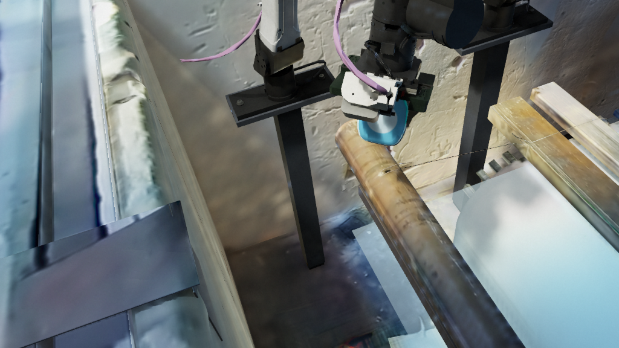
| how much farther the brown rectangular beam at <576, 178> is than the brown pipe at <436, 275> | 17 cm |
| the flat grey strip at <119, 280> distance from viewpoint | 44 cm |
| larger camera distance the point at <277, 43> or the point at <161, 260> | the point at <277, 43> |
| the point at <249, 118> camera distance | 100 cm |
